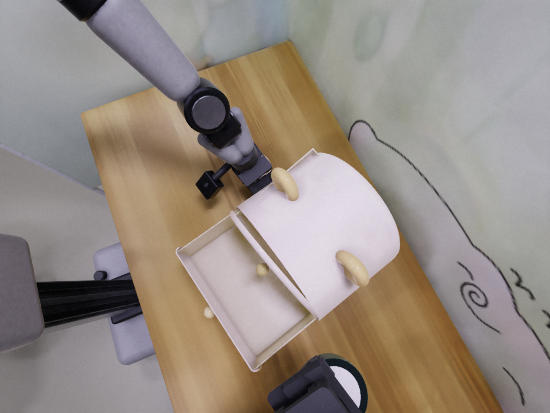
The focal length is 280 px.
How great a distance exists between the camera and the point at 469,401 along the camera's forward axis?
55.0 centimetres

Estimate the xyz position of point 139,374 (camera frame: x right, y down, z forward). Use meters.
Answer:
(-0.591, 0.731, 1.213)

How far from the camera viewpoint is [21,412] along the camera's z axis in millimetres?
1168

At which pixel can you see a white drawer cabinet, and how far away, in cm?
(236, 271), 50.8 cm

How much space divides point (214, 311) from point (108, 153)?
1.560 feet

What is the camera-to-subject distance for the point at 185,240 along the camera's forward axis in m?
0.611

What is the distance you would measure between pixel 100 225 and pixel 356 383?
1417mm

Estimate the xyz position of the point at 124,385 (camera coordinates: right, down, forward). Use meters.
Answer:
(-0.647, 0.773, 1.201)

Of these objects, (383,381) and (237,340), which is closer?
(237,340)

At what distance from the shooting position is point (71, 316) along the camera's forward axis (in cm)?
64.1

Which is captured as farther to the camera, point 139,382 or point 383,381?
point 139,382

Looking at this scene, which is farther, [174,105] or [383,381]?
[174,105]

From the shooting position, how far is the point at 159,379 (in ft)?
3.972

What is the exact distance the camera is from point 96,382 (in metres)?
1.202

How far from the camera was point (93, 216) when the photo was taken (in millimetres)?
1371

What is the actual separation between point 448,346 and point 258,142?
602mm

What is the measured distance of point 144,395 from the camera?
3.919ft

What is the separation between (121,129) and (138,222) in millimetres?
237
